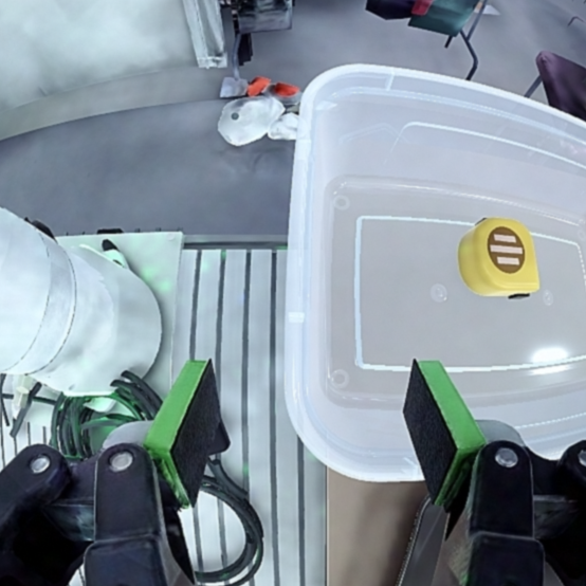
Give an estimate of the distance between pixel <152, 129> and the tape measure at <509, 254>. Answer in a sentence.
My estimate is 155.1 centimetres.
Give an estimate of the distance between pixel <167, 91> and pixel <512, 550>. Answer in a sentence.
My estimate is 182.2 centimetres.
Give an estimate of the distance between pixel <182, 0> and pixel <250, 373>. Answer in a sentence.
My estimate is 157.4 centimetres.
